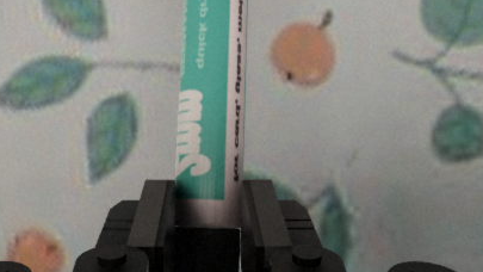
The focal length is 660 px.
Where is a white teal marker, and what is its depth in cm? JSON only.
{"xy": [209, 166], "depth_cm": 14.9}
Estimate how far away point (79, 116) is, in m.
0.252
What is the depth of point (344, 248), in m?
0.247
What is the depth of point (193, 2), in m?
0.161
